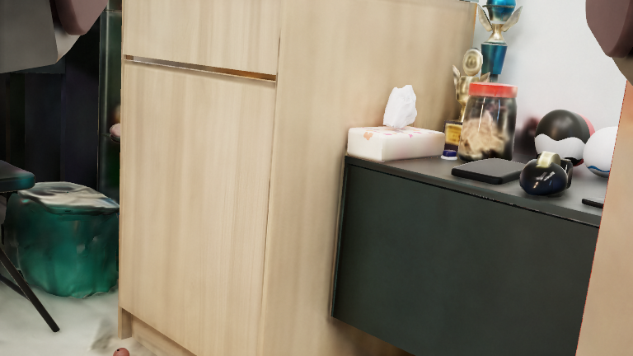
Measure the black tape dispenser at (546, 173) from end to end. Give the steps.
Real size ≈ 7.9 cm
Edge pixels: (543, 196), (549, 151)
Apparent size = √((549 - 543)² + (196 - 151)²) = 45 px
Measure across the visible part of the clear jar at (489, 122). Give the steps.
Real size ≈ 10.6 cm
Edge pixels: (463, 120), (515, 125)
Apparent size = √((515 - 463)² + (125 - 120)²) = 52 px
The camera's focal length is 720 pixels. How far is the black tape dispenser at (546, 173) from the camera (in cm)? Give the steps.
Depth = focal length · real size / apparent size = 720 · 7.9 / 45 = 126.4 cm
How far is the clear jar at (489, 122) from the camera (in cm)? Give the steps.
Depth = focal length · real size / apparent size = 720 · 10.6 / 52 = 146.8 cm
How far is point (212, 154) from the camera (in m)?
1.488
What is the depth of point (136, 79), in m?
1.672
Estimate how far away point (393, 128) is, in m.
1.486
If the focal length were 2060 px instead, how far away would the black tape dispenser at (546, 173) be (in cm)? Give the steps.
Depth = focal length · real size / apparent size = 2060 · 7.9 / 45 = 361.6 cm
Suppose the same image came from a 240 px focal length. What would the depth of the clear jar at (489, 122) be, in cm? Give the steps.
Depth = focal length · real size / apparent size = 240 · 10.6 / 52 = 48.9 cm
